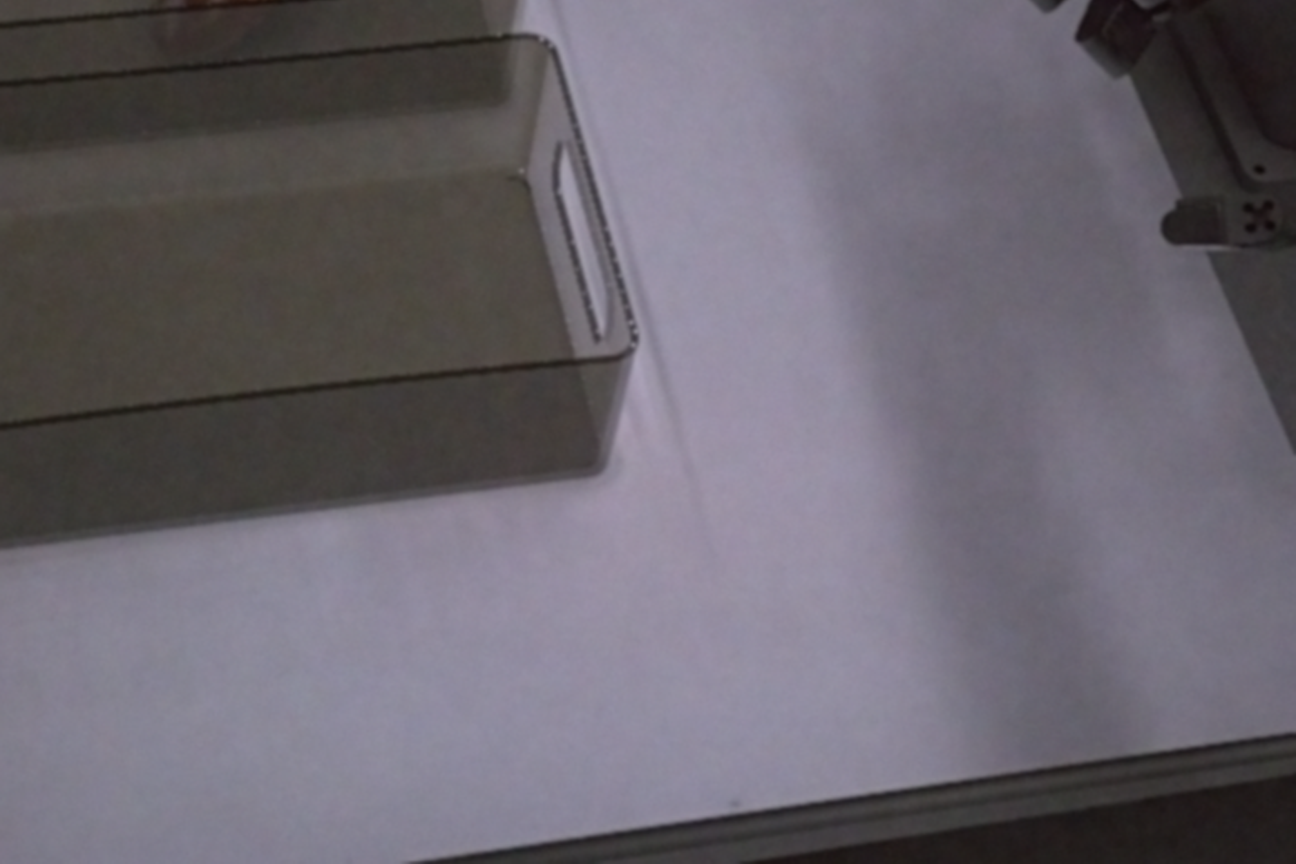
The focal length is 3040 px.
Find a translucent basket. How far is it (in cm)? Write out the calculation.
Location: (186, 300)
Opposite edges: (222, 60), (273, 517)
Size in pixels = √((273 - 222)² + (517 - 60)²) = 460 px
Real size ≈ 17.1 cm
Depth = focal length · real size / size in pixels = 3040 · 17.1 / 460 = 113.0 cm
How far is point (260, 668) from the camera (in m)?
1.048
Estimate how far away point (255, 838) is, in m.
1.008
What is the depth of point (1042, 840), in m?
1.778
